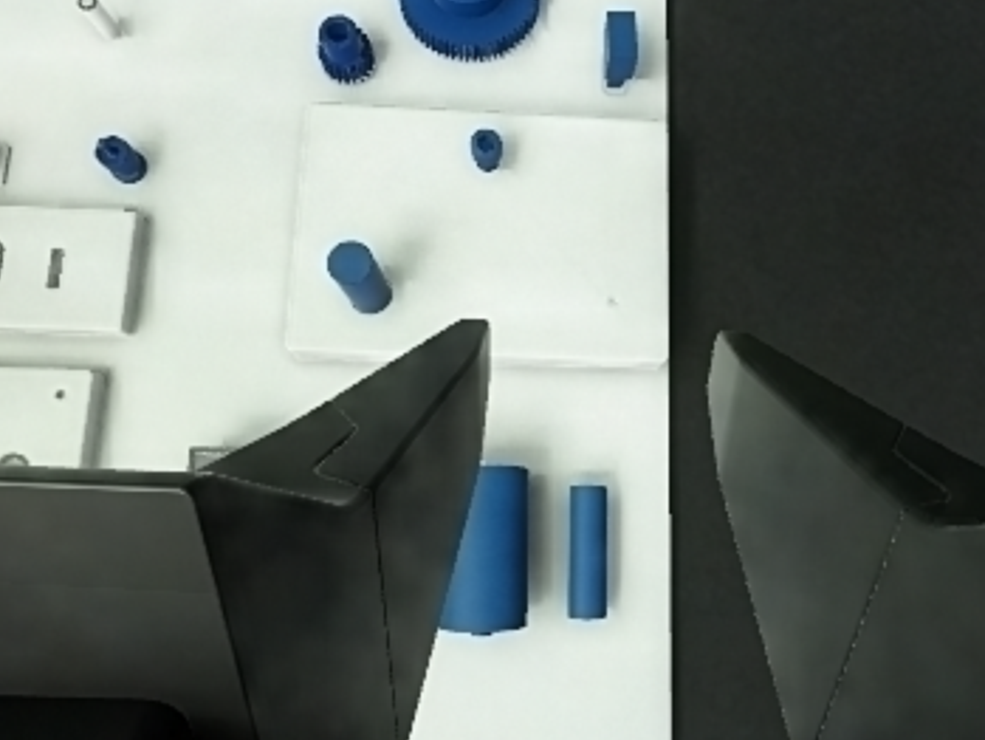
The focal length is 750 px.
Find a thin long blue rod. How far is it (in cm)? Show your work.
Location: (594, 498)
Edge pixels: (587, 485), (587, 620)
Size in the image = 620 - 485 = 135 px
True size ~ 5.0 cm
Depth = focal length * true size / size in the image = 750 * 5.0 / 135 = 27.8 cm
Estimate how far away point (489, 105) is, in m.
0.327
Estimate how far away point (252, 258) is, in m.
0.307
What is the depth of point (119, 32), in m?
0.320
